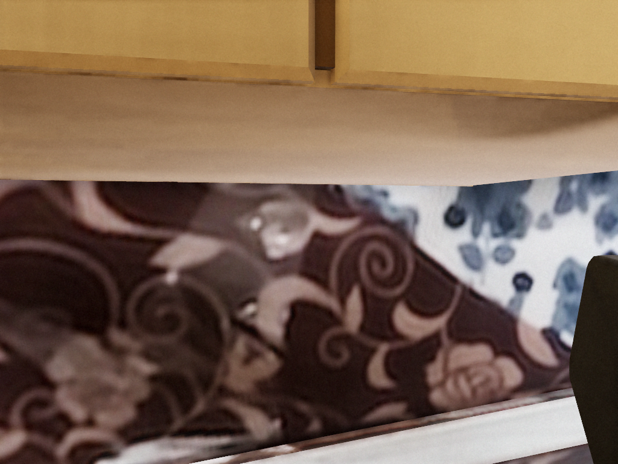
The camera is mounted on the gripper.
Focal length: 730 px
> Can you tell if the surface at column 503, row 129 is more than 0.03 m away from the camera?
yes
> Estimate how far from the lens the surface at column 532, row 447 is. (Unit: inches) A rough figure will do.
~7 in
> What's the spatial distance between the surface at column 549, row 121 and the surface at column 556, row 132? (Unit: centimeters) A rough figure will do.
~1 cm
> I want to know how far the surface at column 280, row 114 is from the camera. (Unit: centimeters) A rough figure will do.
~6 cm
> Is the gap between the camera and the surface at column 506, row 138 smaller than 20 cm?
yes
